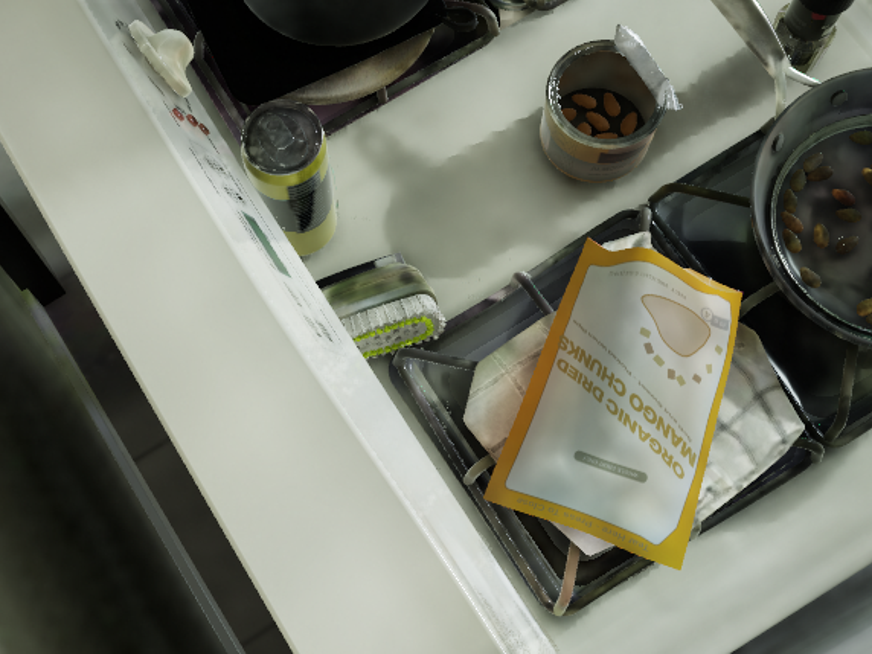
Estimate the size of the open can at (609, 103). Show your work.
Physical size ≈ 10.0 cm
Opposite edges: (544, 149), (661, 68)
Size in pixels = √((661 − 544)² + (149 − 68)²) = 142 px
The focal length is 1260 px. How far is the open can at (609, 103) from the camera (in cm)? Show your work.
Distance = focal length × physical size / size in pixels = 1260 × 10.0 / 142 = 88.7 cm
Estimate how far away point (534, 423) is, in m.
0.819
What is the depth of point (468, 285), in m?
0.921
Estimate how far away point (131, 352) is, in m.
0.632
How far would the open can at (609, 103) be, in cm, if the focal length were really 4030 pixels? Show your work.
Distance = focal length × physical size / size in pixels = 4030 × 10.0 / 142 = 283.8 cm
